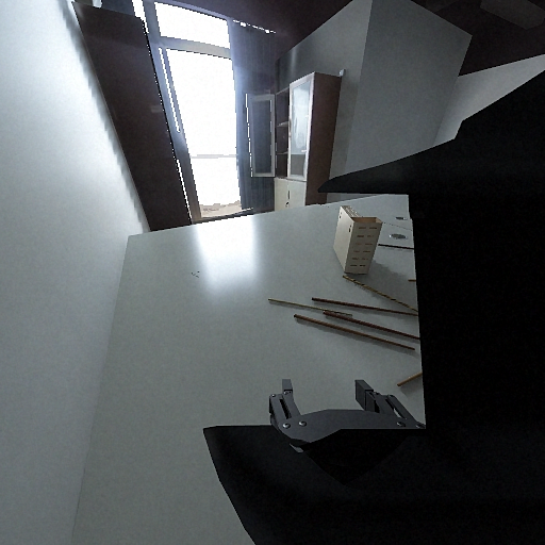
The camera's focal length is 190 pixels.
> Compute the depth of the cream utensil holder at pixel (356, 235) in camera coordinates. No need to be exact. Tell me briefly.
I'd estimate 53 centimeters.
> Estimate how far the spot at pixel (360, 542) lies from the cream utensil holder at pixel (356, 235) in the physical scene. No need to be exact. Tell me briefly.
Estimated: 58 centimeters.
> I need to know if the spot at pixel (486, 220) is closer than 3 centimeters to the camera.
Yep.
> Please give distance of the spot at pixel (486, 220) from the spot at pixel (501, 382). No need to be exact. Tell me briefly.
Close to 1 centimeter.
